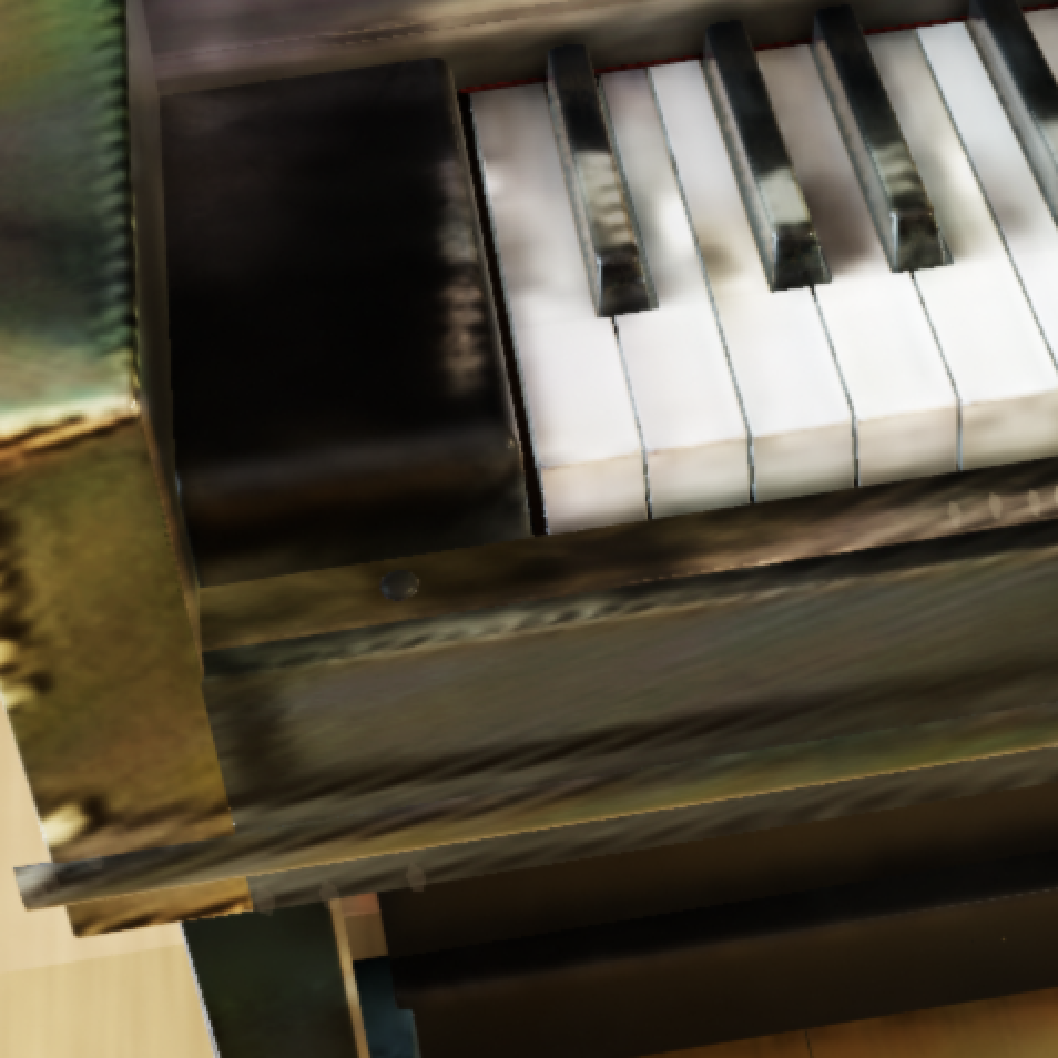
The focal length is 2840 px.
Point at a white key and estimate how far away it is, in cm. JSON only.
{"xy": [575, 464], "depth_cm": 61.9}
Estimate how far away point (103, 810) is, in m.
0.626
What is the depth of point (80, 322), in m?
0.575
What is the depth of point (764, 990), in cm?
134.8
